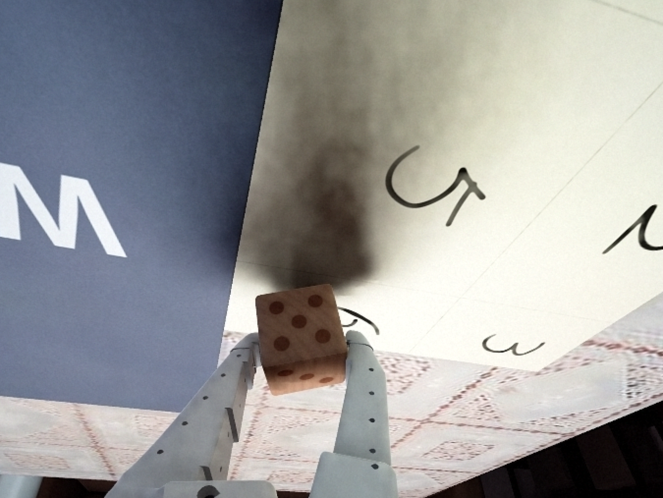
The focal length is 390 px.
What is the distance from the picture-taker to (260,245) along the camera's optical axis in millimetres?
155

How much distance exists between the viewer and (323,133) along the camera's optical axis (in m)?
0.119

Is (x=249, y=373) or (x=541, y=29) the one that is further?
(x=249, y=373)

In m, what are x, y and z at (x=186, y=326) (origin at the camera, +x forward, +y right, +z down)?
(0.198, -0.074, 0.040)

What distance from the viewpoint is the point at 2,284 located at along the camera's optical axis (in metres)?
0.169

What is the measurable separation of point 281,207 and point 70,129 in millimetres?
68

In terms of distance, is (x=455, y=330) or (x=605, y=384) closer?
(x=455, y=330)

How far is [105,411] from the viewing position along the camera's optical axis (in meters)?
0.291

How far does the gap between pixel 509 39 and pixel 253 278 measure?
0.405 feet

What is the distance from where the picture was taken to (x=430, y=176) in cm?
13.2

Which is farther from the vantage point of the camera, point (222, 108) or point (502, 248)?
point (502, 248)

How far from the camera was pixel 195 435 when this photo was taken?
10.6 centimetres

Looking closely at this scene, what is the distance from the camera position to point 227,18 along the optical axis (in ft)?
0.310

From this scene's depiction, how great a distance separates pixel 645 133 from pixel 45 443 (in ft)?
1.556

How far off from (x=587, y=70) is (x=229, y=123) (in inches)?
3.89

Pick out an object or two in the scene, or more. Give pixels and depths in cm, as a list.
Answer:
- wooden cube [312,355]: 13.0 cm

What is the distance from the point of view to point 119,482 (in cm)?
9.1

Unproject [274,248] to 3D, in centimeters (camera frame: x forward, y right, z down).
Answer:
(15.6, -2.3, 0.0)
